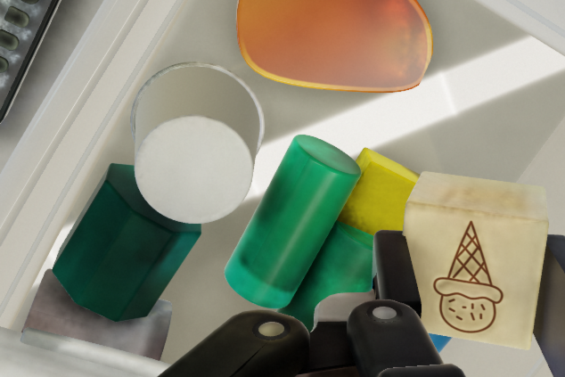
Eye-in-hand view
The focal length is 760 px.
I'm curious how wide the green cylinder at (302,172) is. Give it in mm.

28 mm

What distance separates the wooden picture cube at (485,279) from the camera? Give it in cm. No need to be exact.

16 cm

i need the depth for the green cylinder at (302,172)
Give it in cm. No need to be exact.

27 cm

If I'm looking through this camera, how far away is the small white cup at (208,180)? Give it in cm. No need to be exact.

25 cm

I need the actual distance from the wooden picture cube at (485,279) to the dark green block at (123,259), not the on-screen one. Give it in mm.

148 mm

